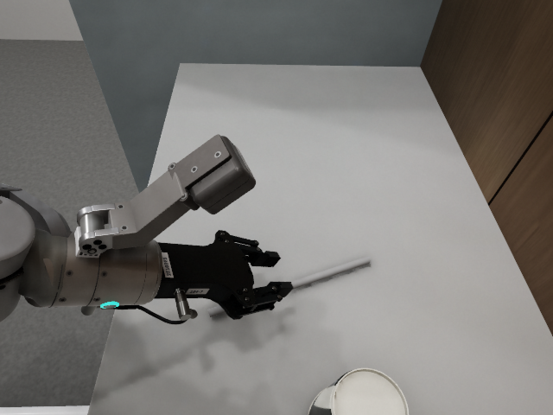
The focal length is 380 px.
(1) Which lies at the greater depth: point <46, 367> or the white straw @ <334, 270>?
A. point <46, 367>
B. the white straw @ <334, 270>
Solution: A.
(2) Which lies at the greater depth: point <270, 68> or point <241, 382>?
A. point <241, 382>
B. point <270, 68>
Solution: B.
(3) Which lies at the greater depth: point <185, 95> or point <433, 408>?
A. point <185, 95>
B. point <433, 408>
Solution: A.
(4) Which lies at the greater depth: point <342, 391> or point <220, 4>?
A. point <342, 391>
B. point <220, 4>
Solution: B.
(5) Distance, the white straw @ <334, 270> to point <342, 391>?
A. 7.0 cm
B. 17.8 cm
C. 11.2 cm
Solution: B.
